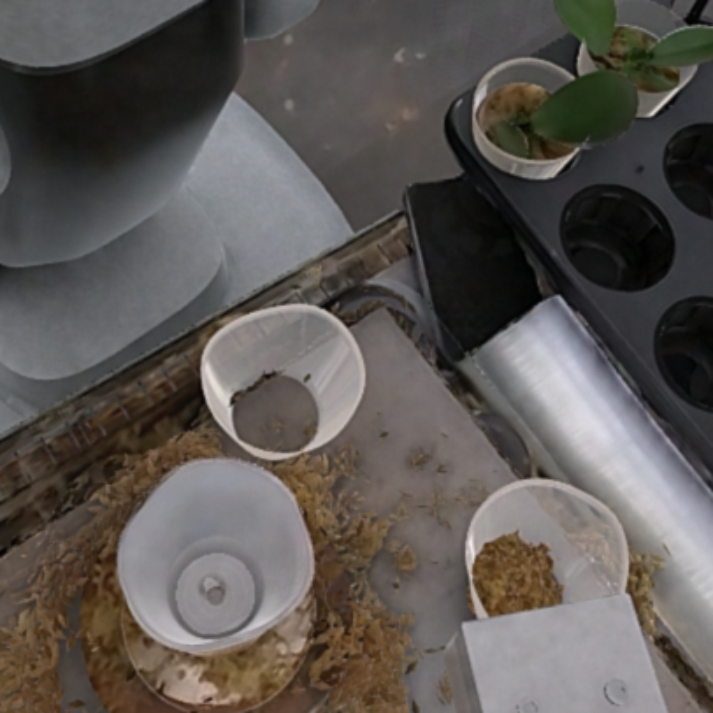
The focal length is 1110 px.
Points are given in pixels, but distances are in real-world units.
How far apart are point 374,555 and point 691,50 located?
38.2 cm

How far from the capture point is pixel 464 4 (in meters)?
1.596

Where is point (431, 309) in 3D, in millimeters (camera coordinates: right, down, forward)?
(47, -30, 694)

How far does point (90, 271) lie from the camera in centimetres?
100.7

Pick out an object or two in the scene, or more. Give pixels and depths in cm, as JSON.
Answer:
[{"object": "plastic cup", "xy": [194, 612], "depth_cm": 53.1}, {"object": "potted seedling", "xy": [655, 71], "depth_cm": 72.3}]

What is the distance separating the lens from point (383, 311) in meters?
0.633

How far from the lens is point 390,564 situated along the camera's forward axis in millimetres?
582

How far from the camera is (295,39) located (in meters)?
1.539

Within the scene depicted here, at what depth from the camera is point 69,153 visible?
1.888 ft

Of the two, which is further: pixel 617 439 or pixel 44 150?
pixel 617 439

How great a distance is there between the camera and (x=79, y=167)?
1.931ft

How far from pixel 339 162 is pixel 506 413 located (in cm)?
85.8

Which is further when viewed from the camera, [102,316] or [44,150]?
[102,316]

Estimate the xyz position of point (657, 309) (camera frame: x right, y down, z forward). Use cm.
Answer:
(18.1, -2.9, 67.0)

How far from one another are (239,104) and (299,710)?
0.807 meters

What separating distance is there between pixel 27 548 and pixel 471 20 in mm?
1227

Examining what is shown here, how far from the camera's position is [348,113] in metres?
1.503

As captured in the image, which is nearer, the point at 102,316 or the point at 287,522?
the point at 287,522
